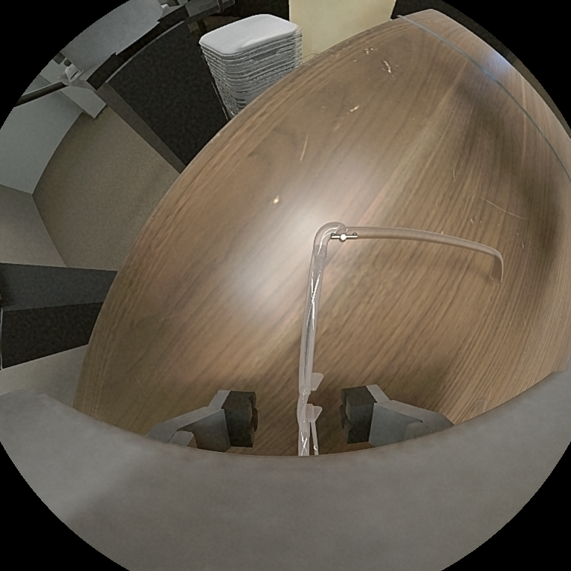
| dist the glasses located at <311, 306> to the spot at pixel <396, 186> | 101 mm. |
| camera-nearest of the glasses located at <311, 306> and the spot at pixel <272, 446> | The glasses located at <311, 306>. |
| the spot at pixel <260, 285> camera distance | 120 mm. |
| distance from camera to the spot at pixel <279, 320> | 120 mm. |
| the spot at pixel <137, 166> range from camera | 1019 mm. |
